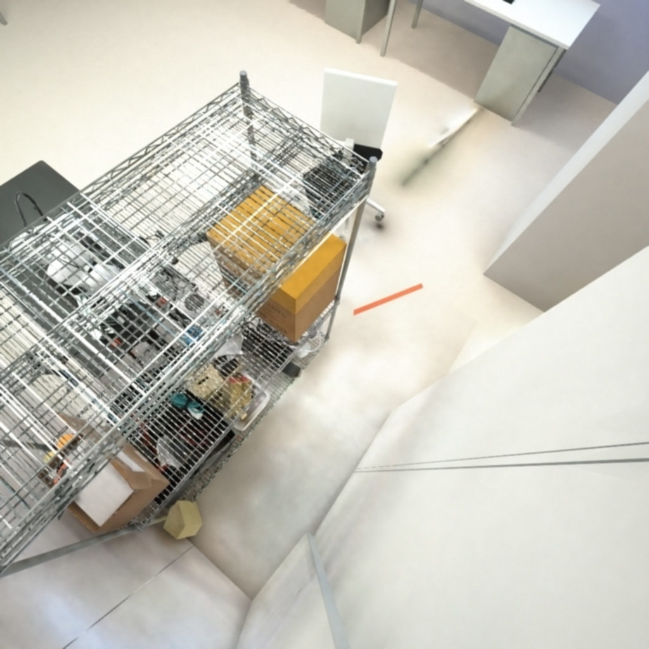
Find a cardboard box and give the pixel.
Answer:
[291, 326]

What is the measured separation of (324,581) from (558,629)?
3.194 feet

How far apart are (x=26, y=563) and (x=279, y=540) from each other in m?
1.44

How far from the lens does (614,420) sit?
459 mm

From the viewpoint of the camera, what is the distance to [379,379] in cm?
243.6

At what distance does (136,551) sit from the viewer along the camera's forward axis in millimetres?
1489

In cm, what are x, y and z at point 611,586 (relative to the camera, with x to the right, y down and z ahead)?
(25.9, 23.7, 32.9)

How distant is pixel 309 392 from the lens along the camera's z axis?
2368 mm

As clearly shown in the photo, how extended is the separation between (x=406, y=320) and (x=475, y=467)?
193.2 centimetres

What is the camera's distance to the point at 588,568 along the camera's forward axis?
0.36 meters

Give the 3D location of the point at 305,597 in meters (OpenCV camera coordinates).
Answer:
(-0.056, 0.822, 1.092)

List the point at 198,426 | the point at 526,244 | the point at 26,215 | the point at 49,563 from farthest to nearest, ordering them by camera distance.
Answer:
the point at 526,244, the point at 26,215, the point at 198,426, the point at 49,563

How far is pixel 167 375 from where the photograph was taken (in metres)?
0.79

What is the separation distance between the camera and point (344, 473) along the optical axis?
86.63 inches

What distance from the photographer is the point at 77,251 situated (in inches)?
44.41

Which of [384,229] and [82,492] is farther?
[384,229]

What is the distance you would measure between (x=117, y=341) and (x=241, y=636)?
1.35 m

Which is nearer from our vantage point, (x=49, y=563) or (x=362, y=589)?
(x=362, y=589)
